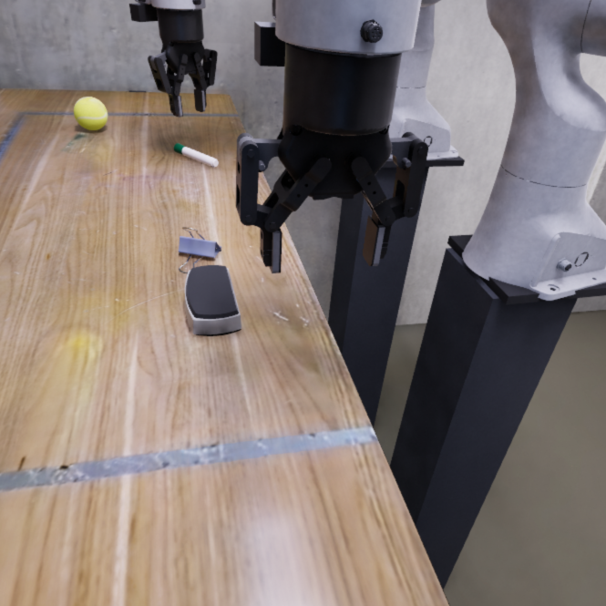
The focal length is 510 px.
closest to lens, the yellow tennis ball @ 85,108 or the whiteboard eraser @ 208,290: whiteboard eraser
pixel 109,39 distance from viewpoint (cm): 134
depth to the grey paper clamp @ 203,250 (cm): 70
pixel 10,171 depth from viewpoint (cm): 91
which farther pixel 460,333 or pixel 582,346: pixel 582,346
